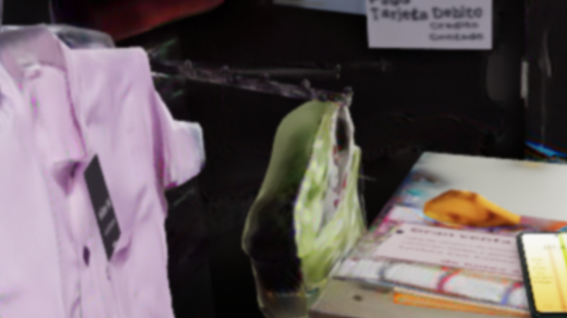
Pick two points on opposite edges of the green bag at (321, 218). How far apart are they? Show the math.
Physical span ~ 13.1 cm
Edge pixels: (257, 196), (364, 233)
Span in the image = sqrt((364 - 257)**2 + (233 - 196)**2) = 113 px
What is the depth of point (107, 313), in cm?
89.6
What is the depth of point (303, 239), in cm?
101.6
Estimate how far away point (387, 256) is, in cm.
105.0
